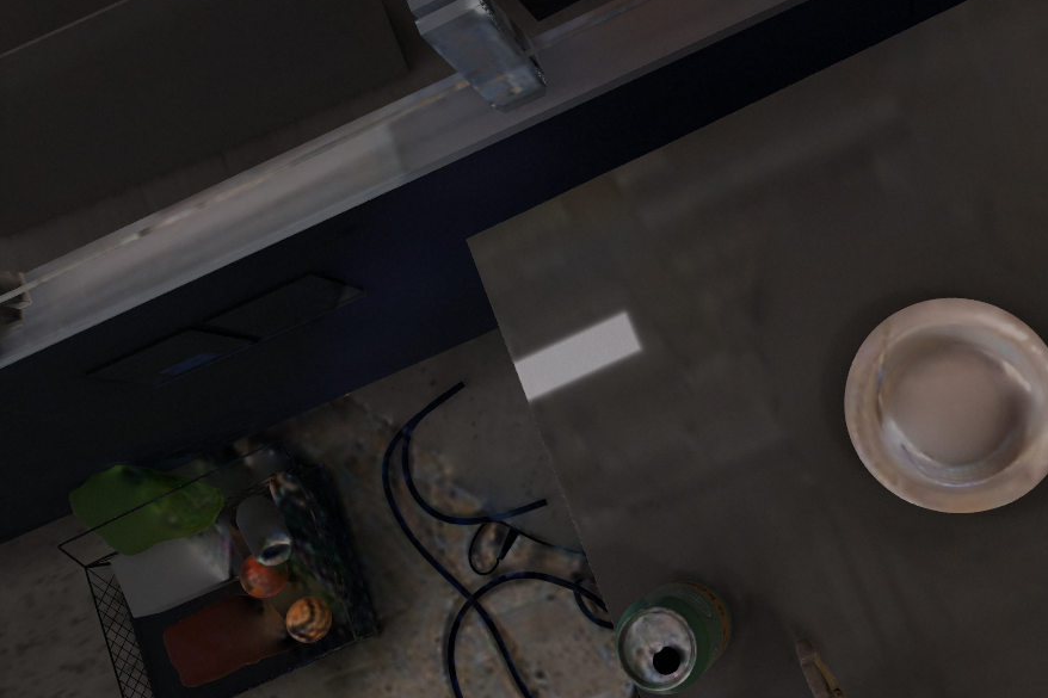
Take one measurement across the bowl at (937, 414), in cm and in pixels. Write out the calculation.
Actual size ≈ 15.0 cm
Opposite edges: (956, 298), (956, 513)
Apparent size = 513 - 298 = 215 px
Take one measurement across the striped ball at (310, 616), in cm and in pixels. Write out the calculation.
Actual size ≈ 7.0 cm
Opposite edges: (292, 635), (325, 602)
Apparent size = sqrt((325 - 292)^2 + (635 - 602)^2) = 47 px
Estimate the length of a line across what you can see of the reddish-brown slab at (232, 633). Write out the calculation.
Actual size ≈ 20.5 cm
Opposite edges: (169, 659), (280, 614)
Apparent size = sqrt((280 - 169)^2 + (659 - 614)^2) = 120 px
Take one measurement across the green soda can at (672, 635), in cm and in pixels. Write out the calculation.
Actual size ≈ 6.4 cm
Opposite edges: (637, 600), (706, 669)
Apparent size = sqrt((706 - 637)^2 + (669 - 600)^2) = 98 px
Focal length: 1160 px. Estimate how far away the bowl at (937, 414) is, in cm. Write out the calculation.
Distance = focal length * actual size / apparent size = 1160 * 15.0 / 215 = 80.9 cm
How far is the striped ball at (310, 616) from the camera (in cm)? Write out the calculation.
Distance = focal length * actual size / apparent size = 1160 * 7.0 / 47 = 172.8 cm
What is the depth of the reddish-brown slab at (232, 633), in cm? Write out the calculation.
Distance = focal length * actual size / apparent size = 1160 * 20.5 / 120 = 198.2 cm
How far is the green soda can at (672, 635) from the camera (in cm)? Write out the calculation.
Distance = focal length * actual size / apparent size = 1160 * 6.4 / 98 = 75.8 cm
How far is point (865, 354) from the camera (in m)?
0.835
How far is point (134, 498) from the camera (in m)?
1.844
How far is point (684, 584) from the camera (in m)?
0.852
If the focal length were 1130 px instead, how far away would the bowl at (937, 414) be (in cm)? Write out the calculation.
Distance = focal length * actual size / apparent size = 1130 * 15.0 / 215 = 78.8 cm
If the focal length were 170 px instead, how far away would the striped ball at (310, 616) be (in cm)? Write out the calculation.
Distance = focal length * actual size / apparent size = 170 * 7.0 / 47 = 25.3 cm
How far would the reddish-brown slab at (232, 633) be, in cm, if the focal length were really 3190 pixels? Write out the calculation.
Distance = focal length * actual size / apparent size = 3190 * 20.5 / 120 = 545.0 cm
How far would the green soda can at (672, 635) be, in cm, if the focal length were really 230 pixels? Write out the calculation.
Distance = focal length * actual size / apparent size = 230 * 6.4 / 98 = 15.0 cm
